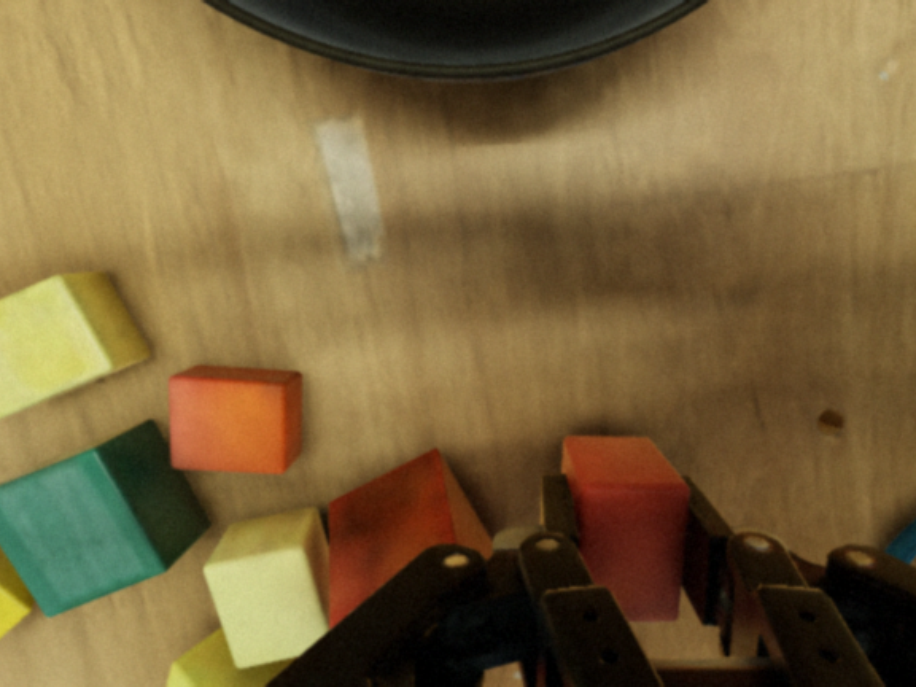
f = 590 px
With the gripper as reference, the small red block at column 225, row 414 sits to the left.
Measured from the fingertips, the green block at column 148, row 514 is 13 cm away.
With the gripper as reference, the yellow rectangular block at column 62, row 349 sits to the left.
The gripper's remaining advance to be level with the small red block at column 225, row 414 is 1 cm.
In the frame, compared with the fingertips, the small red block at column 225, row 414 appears higher.
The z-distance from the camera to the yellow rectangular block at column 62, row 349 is 16 cm.
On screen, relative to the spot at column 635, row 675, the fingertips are higher.
